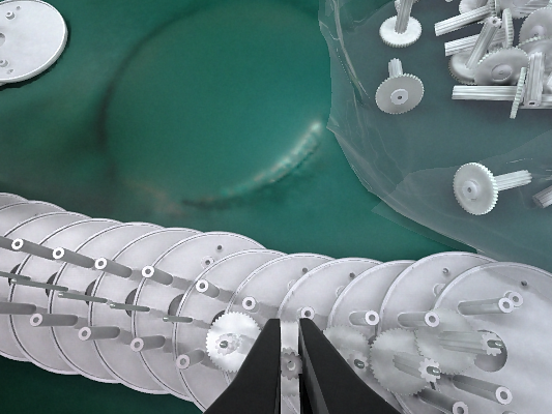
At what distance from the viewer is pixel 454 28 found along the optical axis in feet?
0.550

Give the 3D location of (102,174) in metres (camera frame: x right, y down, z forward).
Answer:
(-0.092, -0.017, 0.179)

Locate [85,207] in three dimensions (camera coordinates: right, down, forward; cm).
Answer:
(-9.7, 0.0, 17.3)

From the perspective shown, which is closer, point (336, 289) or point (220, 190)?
point (336, 289)

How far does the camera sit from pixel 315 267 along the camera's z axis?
0.133 meters

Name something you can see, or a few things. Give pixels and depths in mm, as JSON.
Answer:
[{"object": "upright gear", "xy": [407, 34], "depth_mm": 175}, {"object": "fitted gear", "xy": [397, 354], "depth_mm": 114}, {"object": "disc", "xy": [354, 309], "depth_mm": 126}]

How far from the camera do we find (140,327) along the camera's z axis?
0.135 metres

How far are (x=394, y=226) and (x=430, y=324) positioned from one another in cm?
5.3

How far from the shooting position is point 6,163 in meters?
0.192

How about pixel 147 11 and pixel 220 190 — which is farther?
pixel 147 11

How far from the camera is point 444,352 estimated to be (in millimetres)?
112

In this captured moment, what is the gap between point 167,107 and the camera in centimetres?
18.8

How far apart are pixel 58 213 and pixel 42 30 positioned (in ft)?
0.457

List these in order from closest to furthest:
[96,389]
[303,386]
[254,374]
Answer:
[254,374]
[303,386]
[96,389]

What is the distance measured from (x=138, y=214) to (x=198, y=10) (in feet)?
0.442

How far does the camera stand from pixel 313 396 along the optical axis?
2.41 inches

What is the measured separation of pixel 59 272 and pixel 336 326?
0.388ft

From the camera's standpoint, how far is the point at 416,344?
0.372ft
